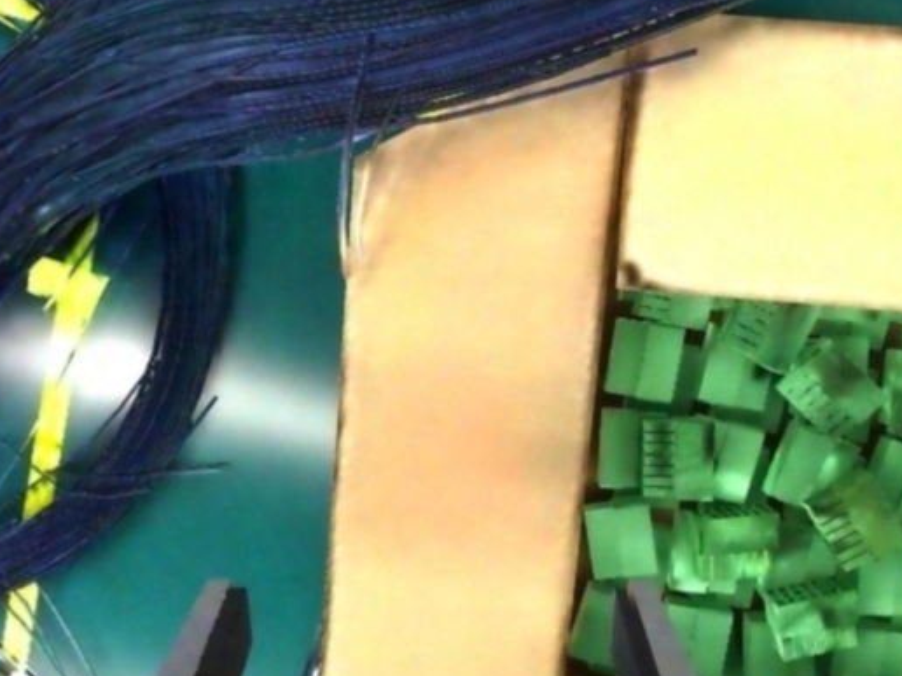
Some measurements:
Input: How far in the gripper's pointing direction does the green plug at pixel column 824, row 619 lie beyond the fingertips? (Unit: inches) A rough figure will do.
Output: The green plug at pixel column 824, row 619 is 4 in ahead.
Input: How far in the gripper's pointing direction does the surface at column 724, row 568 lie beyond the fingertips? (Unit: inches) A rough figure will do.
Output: The surface at column 724, row 568 is 4 in ahead.
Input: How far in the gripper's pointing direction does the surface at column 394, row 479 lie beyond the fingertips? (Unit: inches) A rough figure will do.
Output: The surface at column 394, row 479 is 3 in ahead.
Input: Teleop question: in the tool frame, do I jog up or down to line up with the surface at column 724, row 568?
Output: Shift down.
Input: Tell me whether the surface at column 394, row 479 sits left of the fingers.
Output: yes
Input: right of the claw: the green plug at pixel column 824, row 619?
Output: yes
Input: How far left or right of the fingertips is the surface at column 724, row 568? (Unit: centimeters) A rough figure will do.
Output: Around 9 cm to the right.
